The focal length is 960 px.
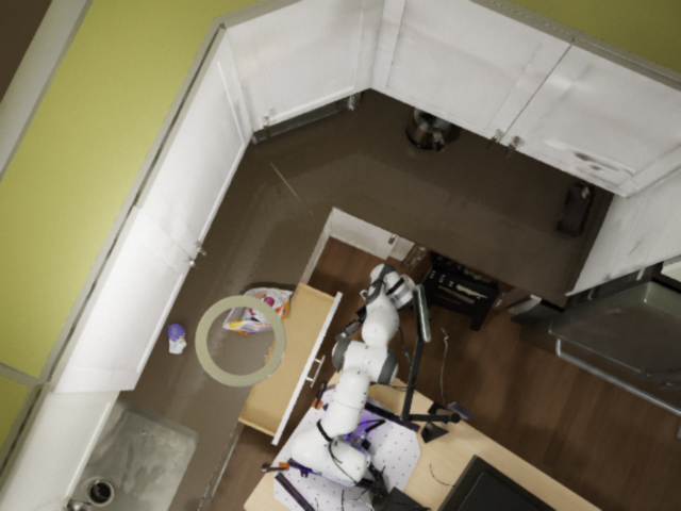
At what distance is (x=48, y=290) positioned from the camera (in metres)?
2.127

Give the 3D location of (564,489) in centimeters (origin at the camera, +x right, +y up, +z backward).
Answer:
(80.3, -83.7, -343.9)

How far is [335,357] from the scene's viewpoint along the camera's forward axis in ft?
10.102

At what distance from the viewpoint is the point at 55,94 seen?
2186 millimetres

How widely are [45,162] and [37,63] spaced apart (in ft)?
0.720

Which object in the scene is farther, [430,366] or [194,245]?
[430,366]

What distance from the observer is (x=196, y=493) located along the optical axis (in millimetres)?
3400

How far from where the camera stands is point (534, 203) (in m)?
3.567

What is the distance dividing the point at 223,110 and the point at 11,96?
668 millimetres

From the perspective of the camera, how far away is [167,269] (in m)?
2.781

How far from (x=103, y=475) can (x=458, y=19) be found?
7.268 feet

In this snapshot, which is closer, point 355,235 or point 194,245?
point 194,245

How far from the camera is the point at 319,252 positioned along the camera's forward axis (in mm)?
4276

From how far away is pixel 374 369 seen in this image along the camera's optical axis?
120.29 inches

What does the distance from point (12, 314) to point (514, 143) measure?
159.8cm

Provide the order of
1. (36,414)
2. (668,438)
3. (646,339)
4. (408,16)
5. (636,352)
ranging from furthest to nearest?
(668,438)
(636,352)
(646,339)
(408,16)
(36,414)

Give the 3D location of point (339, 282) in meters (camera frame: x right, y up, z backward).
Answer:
(-0.002, -0.125, -4.430)
